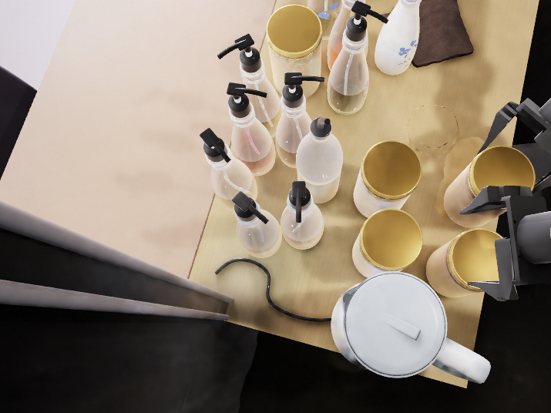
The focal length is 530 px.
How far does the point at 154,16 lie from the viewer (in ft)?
3.45

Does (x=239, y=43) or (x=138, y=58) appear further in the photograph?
(x=138, y=58)

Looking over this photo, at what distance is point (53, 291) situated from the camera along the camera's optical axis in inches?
10.49

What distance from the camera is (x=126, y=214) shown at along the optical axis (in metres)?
0.96

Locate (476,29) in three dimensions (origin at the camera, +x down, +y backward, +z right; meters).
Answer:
(-0.341, -0.999, 0.388)

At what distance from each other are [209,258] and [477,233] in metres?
0.45

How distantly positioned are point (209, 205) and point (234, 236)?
73 millimetres

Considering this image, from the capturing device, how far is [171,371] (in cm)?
74.8

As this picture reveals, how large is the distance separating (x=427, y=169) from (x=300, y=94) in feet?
1.11

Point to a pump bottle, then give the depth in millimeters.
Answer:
(257, 154), 853 millimeters

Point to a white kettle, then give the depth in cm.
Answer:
(392, 307), 65.6 cm

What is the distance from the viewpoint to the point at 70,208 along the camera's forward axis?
38.26 inches

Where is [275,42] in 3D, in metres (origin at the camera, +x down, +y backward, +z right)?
(-0.257, -0.830, 0.000)

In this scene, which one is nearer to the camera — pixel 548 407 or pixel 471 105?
pixel 471 105

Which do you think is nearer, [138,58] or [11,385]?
[11,385]

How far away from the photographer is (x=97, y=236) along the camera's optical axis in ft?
3.14

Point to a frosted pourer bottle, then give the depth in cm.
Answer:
[324, 161], 74.3 cm

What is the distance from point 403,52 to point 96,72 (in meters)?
0.58

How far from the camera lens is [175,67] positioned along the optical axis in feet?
3.35

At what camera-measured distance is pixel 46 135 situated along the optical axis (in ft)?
3.31
